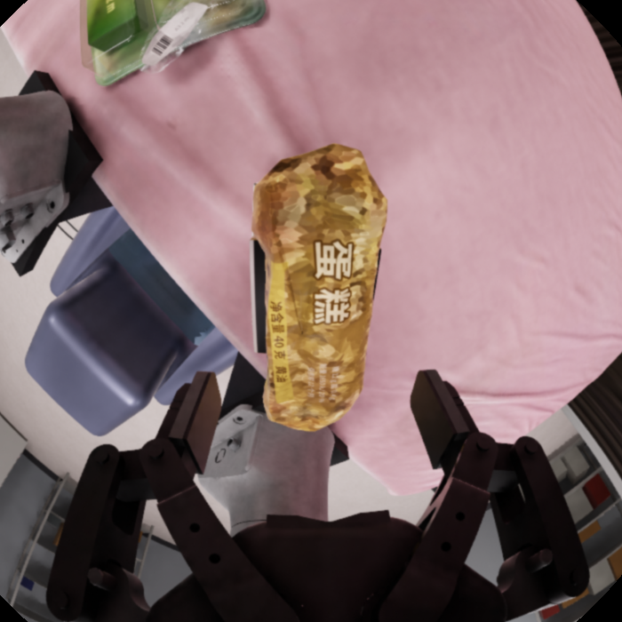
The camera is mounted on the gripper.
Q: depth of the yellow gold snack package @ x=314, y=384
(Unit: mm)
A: Roughly 183 millimetres.
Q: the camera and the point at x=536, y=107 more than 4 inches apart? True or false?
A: True.
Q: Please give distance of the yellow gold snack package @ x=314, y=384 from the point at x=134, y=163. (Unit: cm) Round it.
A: Estimated: 26 centimetres.
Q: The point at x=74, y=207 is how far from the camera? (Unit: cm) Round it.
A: The camera is 27 centimetres from the point at x=74, y=207.
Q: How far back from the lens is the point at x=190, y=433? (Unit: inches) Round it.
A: Looks like 3 inches.
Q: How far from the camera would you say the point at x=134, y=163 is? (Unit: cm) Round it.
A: It's 22 centimetres away.
